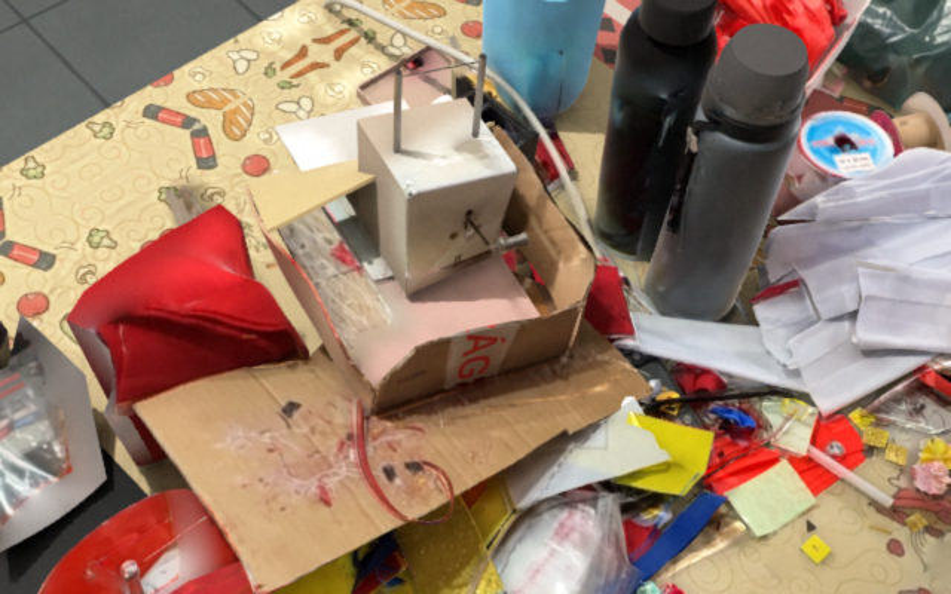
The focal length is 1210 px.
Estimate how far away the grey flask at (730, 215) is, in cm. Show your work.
True size ~ 7.1 cm
Edge pixels: (671, 199), (766, 225)
Size in the image = sqrt((766 - 671)**2 + (225 - 199)**2) = 98 px
Distance from the camera = focal length * true size / size in the image = 1210 * 7.1 / 98 = 87.7 cm
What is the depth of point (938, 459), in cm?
85.7
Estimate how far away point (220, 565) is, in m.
0.727
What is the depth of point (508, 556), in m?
0.793
